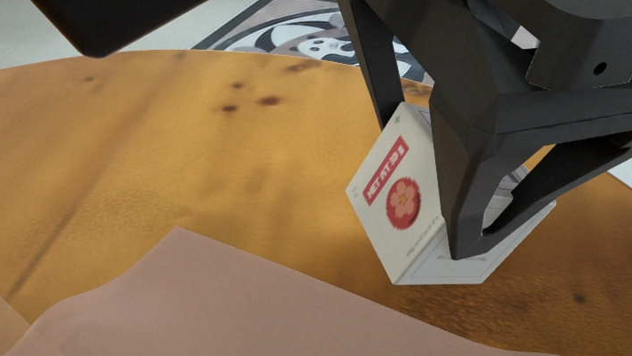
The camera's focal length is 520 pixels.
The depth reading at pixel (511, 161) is 10.9 centimetres.
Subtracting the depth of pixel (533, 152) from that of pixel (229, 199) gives 17.2 centimetres.
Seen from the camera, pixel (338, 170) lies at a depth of 29.3 centimetres.
